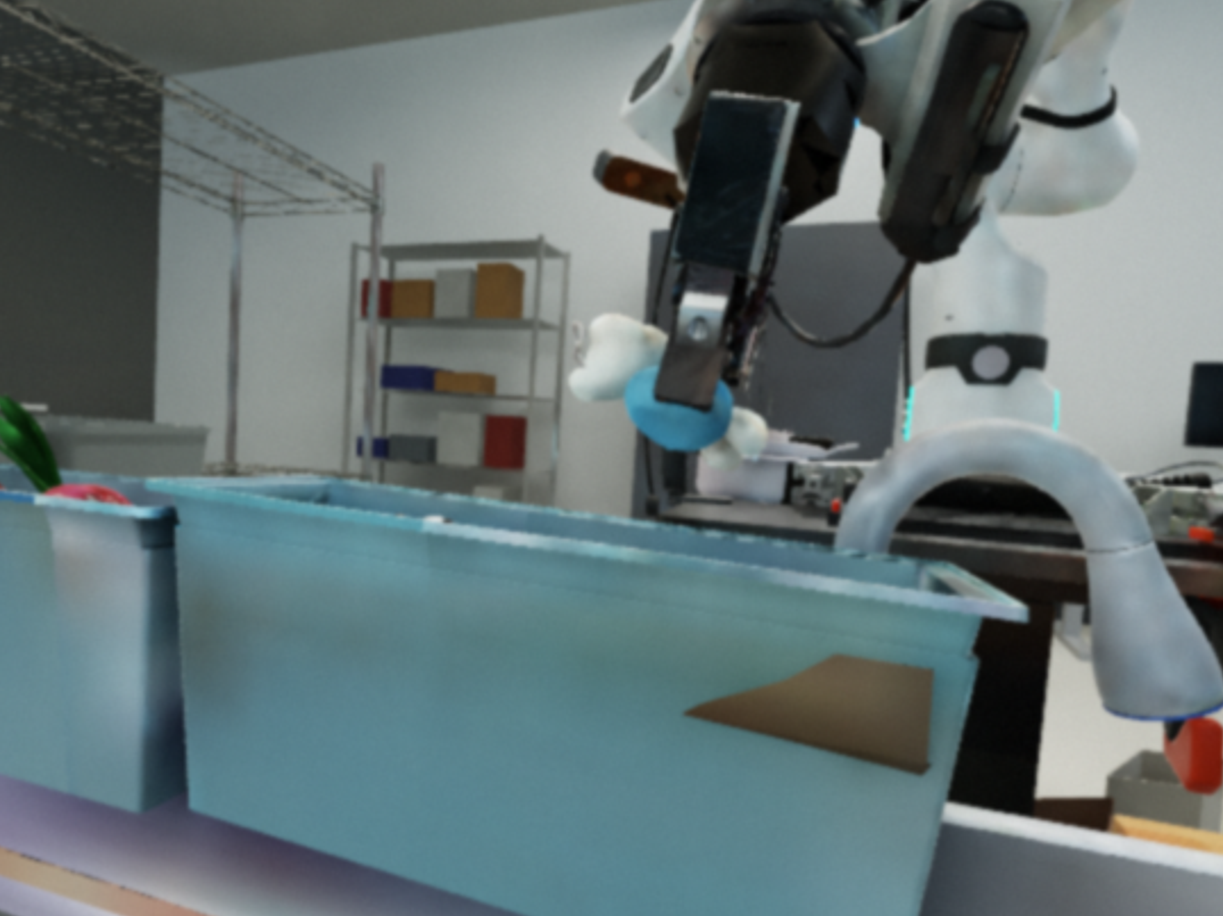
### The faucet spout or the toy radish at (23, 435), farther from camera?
I think the toy radish.

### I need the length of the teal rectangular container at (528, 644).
I'd say 9.6 inches.

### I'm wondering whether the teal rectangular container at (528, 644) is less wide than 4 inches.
No

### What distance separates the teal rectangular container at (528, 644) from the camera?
9.1 inches or so.

